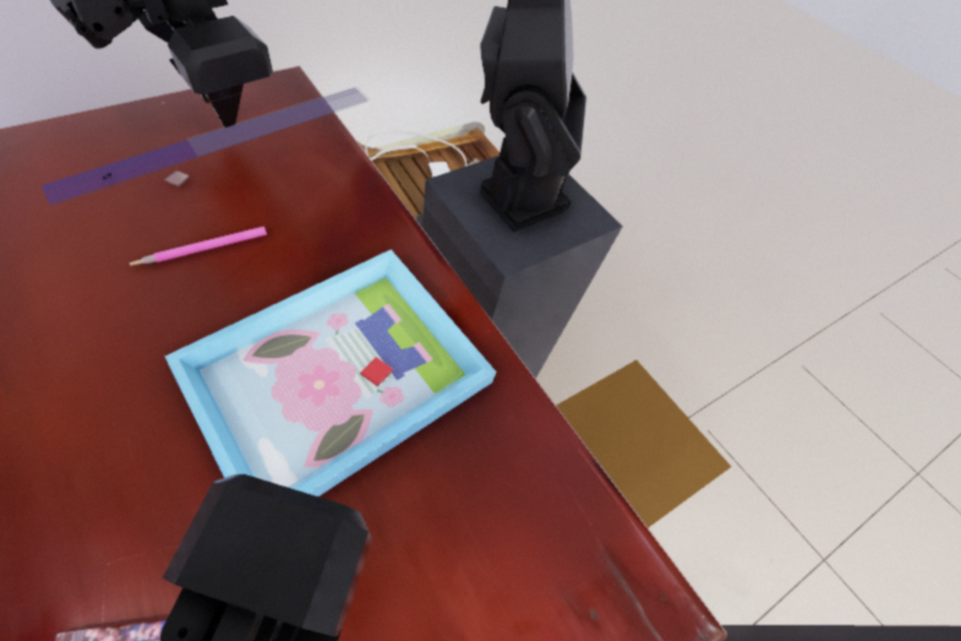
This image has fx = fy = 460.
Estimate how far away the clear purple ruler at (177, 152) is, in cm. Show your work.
Actual size ≈ 32.2 cm
Edges: (45, 196), (363, 92)
Size in the image = √((363 − 45)² + (196 − 92)²) = 335 px
Depth = focal length × actual size ÷ size in the image = 460 × 32.2 ÷ 335 = 44.2 cm
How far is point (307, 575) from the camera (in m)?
0.15
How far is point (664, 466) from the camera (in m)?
0.74
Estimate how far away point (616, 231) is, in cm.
44.4
